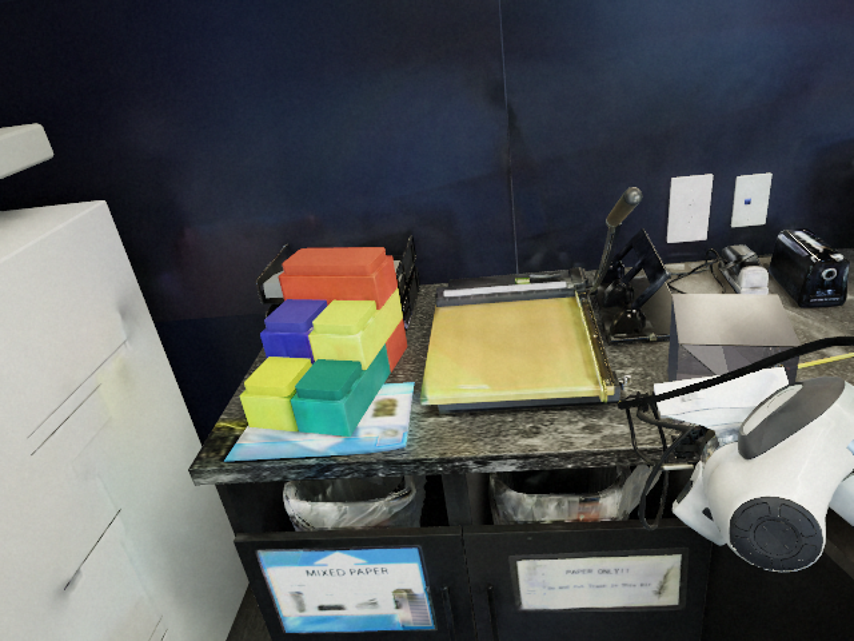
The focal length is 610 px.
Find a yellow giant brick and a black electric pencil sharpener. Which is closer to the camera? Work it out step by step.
Yellow giant brick: pixel (278, 387), depth ≈ 100.3 cm
Black electric pencil sharpener: pixel (827, 271), depth ≈ 112.1 cm
Compare the depths: 100.3 < 112.1
Closer to the camera: yellow giant brick
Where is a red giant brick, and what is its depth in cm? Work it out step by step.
Pixel: (319, 282)
Endpoints: (279, 278), (396, 278)
Size in the image = 396 - 279 = 117 px
True size ≈ 21.7 cm
Depth = focal length · true size / size in the image = 610 · 21.7 / 117 = 113.1 cm
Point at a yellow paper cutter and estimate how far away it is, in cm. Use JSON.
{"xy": [471, 338], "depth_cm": 113.3}
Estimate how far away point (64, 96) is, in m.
1.34
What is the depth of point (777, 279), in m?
1.26
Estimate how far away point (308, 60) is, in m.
1.27
